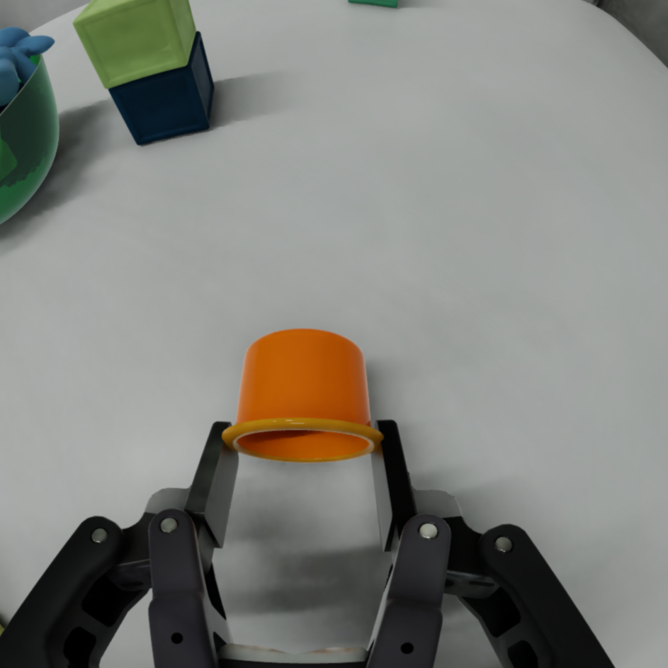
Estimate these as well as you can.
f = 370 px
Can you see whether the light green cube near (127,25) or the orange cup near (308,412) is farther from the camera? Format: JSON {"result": "light green cube"}
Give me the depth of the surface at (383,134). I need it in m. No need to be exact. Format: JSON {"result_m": 0.21}
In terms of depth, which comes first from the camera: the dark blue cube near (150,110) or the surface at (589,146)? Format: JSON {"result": "dark blue cube near (150,110)"}
